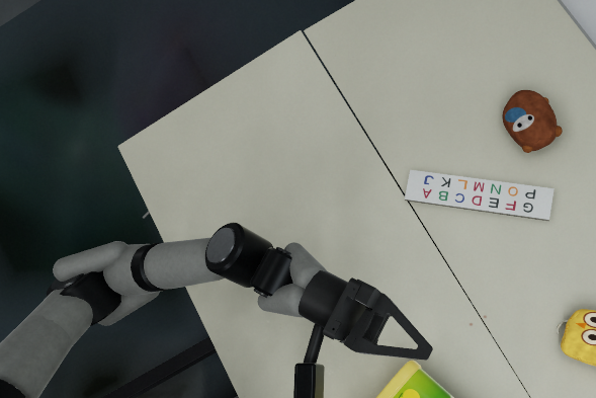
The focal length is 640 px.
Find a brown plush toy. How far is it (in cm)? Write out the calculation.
Position in the image: (539, 128)
Edges: (516, 92), (543, 147)
Size in the image = sqrt((543 - 516)^2 + (147 - 92)^2) = 61 px
Physical size ≈ 9.8 cm
Depth = focal length * physical size / size in the image = 640 * 9.8 / 61 = 102.8 cm
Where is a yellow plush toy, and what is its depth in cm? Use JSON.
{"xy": [592, 344], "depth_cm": 90.7}
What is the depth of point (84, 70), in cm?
211.5
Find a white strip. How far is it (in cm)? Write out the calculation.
Position in the image: (540, 202)
Edges: (406, 184), (551, 204)
Size in the image = sqrt((551 - 406)^2 + (204 - 184)^2) = 146 px
Physical size ≈ 23.2 cm
Depth = focal length * physical size / size in the image = 640 * 23.2 / 146 = 101.7 cm
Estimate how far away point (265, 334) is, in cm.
103.7
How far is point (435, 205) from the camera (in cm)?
103.2
